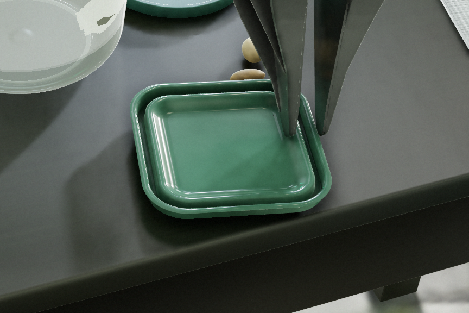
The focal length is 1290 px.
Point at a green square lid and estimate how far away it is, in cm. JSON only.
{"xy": [206, 152], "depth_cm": 62.9}
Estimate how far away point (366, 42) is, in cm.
71.1
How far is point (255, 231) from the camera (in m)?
0.61
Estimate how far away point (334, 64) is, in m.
0.61
